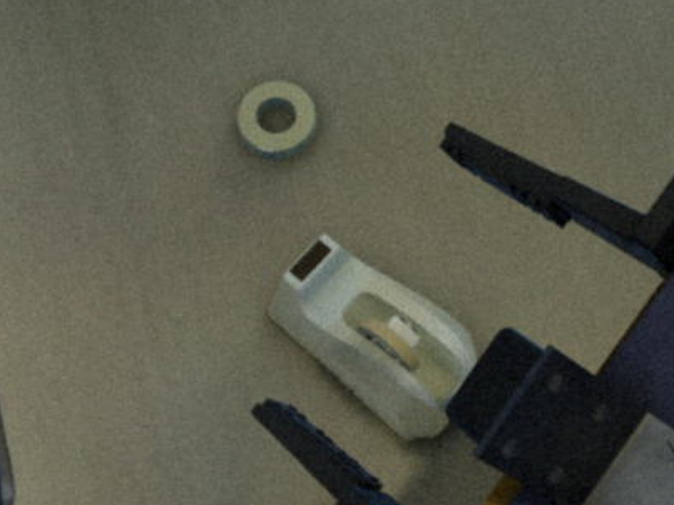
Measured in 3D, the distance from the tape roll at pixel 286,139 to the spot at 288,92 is 3.1 cm.
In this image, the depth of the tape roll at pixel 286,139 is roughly 68.1 cm.
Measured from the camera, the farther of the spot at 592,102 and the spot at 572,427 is the spot at 592,102.
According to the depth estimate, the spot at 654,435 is 24.8 cm from the camera.
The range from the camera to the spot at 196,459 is 62.5 cm.
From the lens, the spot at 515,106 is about 70.0 cm away.
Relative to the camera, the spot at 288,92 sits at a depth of 69.2 cm.
